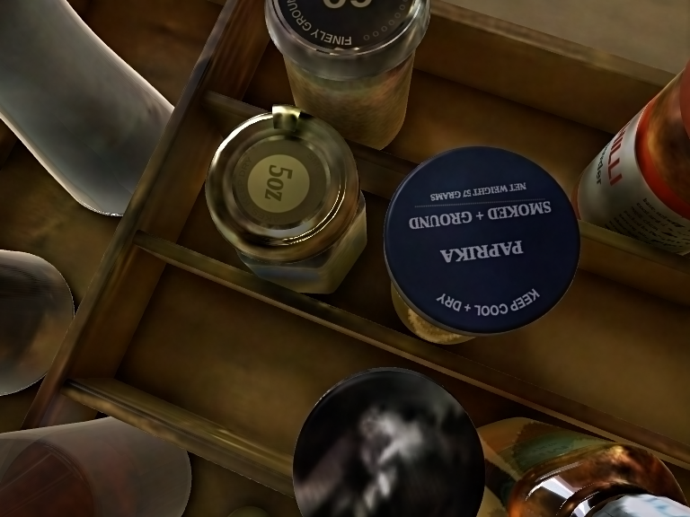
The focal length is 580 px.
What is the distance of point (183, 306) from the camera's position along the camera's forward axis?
0.253m

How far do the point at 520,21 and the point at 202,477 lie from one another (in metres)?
0.258

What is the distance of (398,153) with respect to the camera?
0.863ft

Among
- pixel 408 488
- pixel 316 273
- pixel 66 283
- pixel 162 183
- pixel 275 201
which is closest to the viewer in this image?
pixel 408 488

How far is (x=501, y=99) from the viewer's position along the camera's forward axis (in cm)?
26.6

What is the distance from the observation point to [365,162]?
225 mm

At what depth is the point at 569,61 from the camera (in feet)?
0.733

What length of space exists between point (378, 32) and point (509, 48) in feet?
0.245

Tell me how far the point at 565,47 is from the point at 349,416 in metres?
0.165

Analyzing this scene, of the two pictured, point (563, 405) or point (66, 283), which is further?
point (66, 283)

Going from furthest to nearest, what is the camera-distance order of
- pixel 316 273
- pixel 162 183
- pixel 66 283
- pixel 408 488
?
pixel 66 283 → pixel 162 183 → pixel 316 273 → pixel 408 488

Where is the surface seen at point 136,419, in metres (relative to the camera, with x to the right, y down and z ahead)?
(-0.074, 0.058, 0.205)

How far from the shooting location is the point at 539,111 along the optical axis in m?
0.264

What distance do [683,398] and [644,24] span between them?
6.98 inches

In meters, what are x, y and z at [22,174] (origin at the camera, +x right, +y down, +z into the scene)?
(-0.152, -0.040, 0.271)

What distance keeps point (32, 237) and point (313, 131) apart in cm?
15.7

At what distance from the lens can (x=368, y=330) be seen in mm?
207

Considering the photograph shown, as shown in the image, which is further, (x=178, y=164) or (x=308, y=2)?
(x=178, y=164)

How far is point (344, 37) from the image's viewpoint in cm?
18.2

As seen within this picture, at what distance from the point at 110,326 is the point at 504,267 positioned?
15.9 cm

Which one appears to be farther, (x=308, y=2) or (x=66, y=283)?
(x=66, y=283)

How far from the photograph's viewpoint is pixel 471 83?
0.869 ft

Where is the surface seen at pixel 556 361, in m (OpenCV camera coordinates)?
(0.088, 0.043, 0.240)
